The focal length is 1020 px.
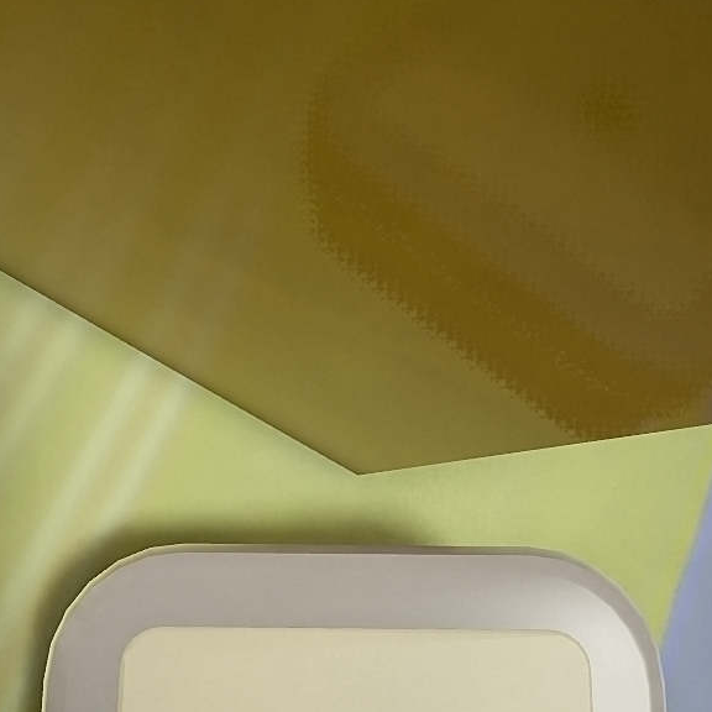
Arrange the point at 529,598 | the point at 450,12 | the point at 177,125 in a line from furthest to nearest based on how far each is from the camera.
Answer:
the point at 529,598, the point at 177,125, the point at 450,12

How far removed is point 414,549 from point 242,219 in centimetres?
4.0

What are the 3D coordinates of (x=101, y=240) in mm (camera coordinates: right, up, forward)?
(-28, 13, 110)

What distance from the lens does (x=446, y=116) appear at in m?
0.07

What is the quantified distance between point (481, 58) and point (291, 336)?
55mm

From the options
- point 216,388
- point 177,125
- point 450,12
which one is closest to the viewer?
point 450,12

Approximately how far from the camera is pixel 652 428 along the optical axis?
0.336 feet

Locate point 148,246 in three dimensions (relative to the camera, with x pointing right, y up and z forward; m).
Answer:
(-0.022, 0.012, 0.107)

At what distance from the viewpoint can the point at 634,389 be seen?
0.10m

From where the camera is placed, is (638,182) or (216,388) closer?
(638,182)

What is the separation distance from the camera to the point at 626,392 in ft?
0.32

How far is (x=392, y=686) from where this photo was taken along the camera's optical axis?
0.339 feet

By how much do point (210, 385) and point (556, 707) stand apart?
0.06 meters

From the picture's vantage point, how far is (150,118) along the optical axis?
3.33 inches

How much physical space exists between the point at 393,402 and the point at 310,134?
4.9 centimetres

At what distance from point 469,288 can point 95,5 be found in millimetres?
39

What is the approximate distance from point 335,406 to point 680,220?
0.07 meters

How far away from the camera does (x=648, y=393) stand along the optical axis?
0.10 metres

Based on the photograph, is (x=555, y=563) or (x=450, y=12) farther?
(x=555, y=563)

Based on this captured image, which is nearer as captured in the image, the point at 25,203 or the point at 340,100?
the point at 340,100

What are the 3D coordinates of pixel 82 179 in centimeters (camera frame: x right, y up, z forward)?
(-2.7, 1.7, 9.9)

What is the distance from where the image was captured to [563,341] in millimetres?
93

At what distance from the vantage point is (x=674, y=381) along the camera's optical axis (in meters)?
0.09
